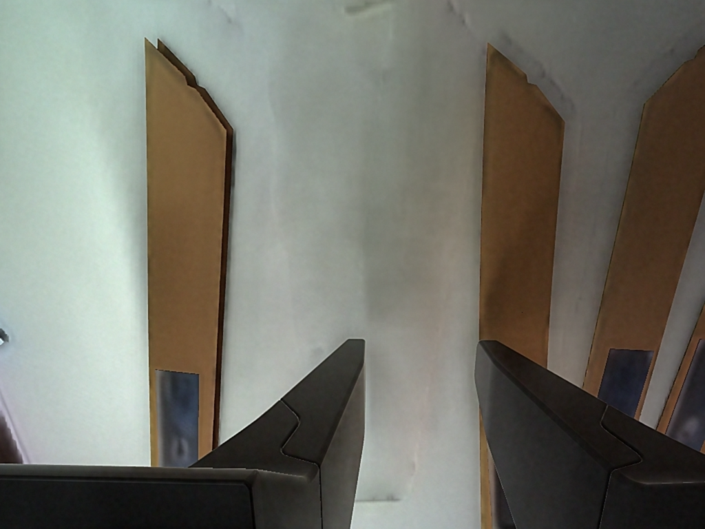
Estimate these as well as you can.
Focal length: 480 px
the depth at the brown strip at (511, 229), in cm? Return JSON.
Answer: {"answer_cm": 11.1}
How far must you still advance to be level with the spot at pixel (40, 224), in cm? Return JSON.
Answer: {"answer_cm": 1.2}
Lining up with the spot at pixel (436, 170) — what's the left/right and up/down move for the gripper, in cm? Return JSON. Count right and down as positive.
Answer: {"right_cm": 0.3, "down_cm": -4.1}
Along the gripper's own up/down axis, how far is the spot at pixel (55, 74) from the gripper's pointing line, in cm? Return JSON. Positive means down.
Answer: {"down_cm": -6.2}
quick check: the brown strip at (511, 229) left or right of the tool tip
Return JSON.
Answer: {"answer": "right"}
